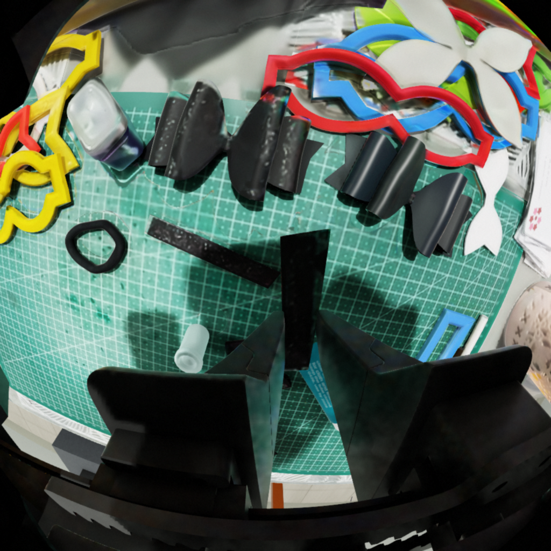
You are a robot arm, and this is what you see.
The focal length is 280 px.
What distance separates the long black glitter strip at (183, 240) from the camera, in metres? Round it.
It's about 0.15 metres away.

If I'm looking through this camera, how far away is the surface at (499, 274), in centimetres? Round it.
16 centimetres, roughly.

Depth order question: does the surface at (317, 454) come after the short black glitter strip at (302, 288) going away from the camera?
Yes

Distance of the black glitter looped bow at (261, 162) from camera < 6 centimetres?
No

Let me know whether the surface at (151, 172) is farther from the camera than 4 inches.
Yes

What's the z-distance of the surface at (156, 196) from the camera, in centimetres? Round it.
About 14 centimetres from the camera.

